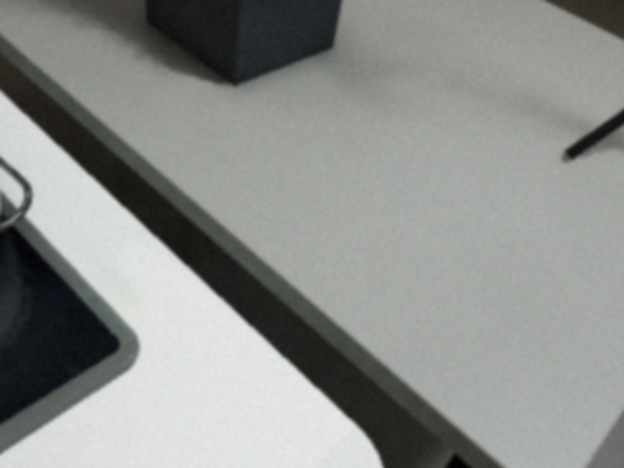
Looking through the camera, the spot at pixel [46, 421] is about 25cm away.
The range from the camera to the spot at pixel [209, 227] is 51cm.
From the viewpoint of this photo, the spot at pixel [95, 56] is 63cm away.
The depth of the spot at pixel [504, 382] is 43cm.
